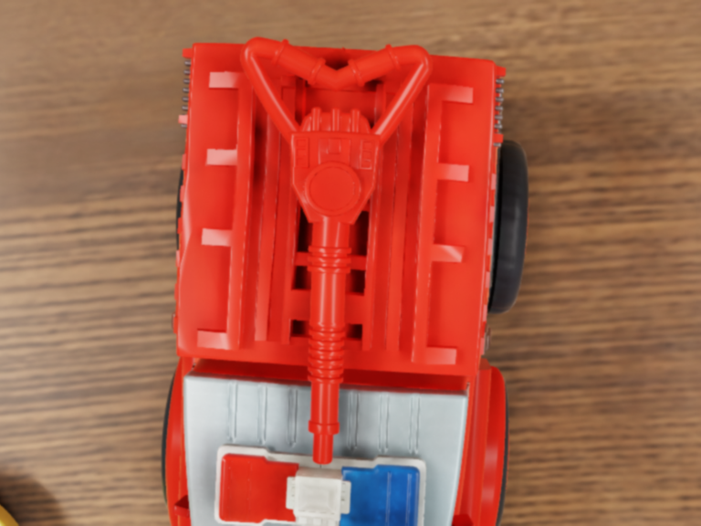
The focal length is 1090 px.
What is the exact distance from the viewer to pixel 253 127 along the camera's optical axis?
152 mm

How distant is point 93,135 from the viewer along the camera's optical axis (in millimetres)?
221

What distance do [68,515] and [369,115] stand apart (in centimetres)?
12.0

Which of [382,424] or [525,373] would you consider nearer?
[382,424]

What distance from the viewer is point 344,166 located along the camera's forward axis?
0.472 feet

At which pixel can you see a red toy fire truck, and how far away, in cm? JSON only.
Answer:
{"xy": [360, 247], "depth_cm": 15.4}

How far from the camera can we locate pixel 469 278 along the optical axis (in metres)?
0.15

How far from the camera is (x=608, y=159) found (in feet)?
0.71

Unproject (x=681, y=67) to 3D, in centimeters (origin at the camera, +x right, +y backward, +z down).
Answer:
(6.6, -21.4, -3.9)

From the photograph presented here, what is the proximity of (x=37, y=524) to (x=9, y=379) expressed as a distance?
31 millimetres

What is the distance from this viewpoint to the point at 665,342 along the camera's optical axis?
0.713 feet

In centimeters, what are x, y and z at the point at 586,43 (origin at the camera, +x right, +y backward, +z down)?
(4.7, -21.5, -4.4)

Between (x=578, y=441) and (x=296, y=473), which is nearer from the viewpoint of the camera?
(x=296, y=473)

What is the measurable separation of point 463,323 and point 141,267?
9.1 centimetres

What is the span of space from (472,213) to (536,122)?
0.229ft

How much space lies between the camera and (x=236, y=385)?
0.15 meters

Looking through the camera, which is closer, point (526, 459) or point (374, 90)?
point (374, 90)

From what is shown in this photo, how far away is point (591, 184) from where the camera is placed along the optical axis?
0.710ft
